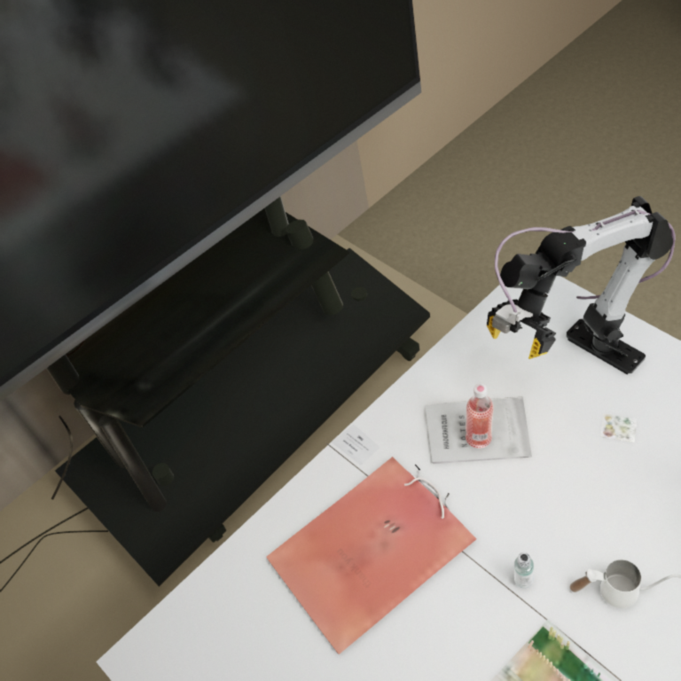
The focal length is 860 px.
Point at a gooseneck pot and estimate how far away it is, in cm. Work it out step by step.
Location: (620, 573)
Endpoints: (618, 607), (630, 562)
Size in pixels = √((630 − 618)² + (607 − 562)²) = 47 px
Actual size ≈ 10.0 cm
Distance from the camera = focal length × actual size ÷ size in pixels = 860 × 10.0 ÷ 47 = 183.0 cm
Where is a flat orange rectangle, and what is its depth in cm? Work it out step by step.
Location: (400, 532)
Endpoints: (302, 605), (440, 496)
Size in pixels = √((440 − 302)² + (605 − 496)²) = 176 px
Actual size ≈ 40.5 cm
Distance from the camera = focal length × actual size ÷ size in pixels = 860 × 40.5 ÷ 176 = 197.9 cm
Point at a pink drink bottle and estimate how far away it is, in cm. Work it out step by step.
Location: (478, 439)
Endpoints: (466, 421), (492, 422)
Size in pixels = √((492 − 466)² + (422 − 421)²) = 26 px
Actual size ≈ 5.9 cm
Distance from the camera = focal length × actual size ÷ size in pixels = 860 × 5.9 ÷ 26 = 195.2 cm
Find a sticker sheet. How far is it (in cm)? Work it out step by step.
Location: (616, 423)
Endpoints: (602, 425), (635, 430)
Size in pixels = √((635 − 602)² + (430 − 425)²) = 33 px
Actual size ≈ 7.8 cm
Distance from the camera = focal length × actual size ÷ size in pixels = 860 × 7.8 ÷ 33 = 203.3 cm
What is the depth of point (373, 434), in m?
2.18
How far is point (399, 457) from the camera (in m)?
2.13
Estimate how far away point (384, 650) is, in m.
1.84
